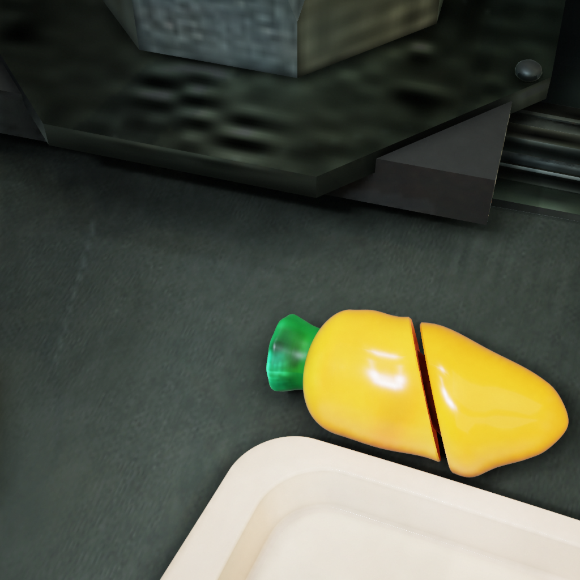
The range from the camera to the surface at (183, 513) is 28.4 centimeters.
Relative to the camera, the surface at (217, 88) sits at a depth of 33.0 centimeters.
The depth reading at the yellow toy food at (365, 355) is 27.2 centimeters.
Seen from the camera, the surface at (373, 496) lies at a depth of 27.6 centimeters.
